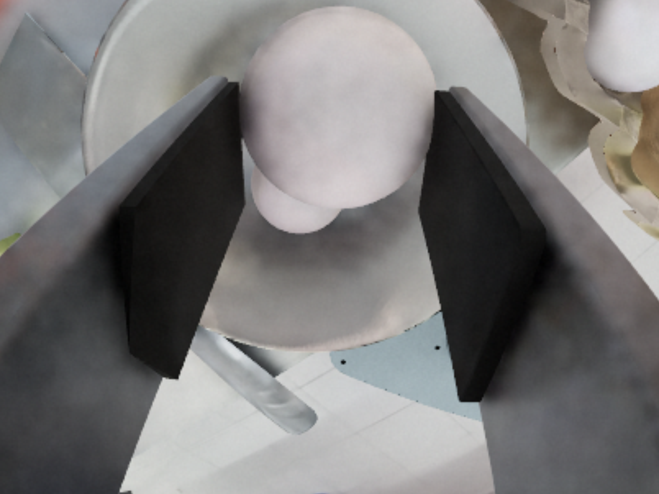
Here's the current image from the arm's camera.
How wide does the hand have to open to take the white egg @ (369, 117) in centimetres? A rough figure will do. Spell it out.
Four centimetres
